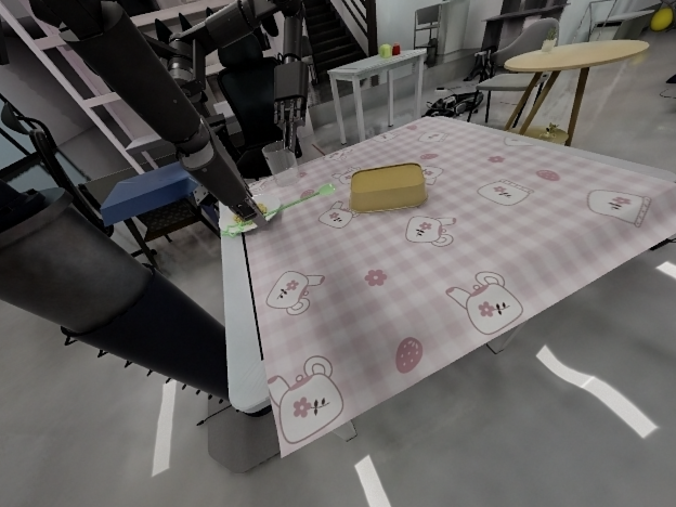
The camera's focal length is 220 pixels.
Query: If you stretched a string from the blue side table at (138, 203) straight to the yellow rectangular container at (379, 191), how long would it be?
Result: 160.5 centimetres
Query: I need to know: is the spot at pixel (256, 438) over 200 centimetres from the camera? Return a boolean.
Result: false
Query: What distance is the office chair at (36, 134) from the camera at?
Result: It's roughly 111.9 centimetres from the lens.
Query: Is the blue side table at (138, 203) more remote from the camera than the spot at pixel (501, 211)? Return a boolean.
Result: true
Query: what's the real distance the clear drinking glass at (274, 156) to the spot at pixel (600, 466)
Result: Somewhere around 133.0 centimetres.
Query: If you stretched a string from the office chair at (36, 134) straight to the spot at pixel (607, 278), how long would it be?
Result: It comes to 288.7 centimetres.
